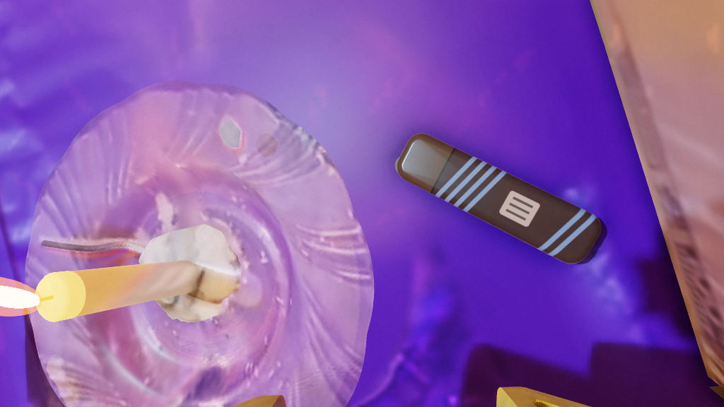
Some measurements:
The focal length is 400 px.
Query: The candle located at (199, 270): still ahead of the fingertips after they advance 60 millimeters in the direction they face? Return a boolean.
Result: true
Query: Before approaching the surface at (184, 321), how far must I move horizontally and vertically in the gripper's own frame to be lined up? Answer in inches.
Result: left by 3.9; down by 1.9
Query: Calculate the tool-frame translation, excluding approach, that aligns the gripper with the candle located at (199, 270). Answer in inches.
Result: left by 3.5; down by 0.8
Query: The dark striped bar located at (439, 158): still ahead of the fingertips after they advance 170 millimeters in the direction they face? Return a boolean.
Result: false
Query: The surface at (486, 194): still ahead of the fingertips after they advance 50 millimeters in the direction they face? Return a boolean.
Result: true
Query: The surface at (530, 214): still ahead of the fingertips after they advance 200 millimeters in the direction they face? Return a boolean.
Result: false
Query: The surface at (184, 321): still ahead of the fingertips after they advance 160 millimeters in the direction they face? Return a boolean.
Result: false
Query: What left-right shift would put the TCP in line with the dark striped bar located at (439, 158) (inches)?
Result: right by 0.9
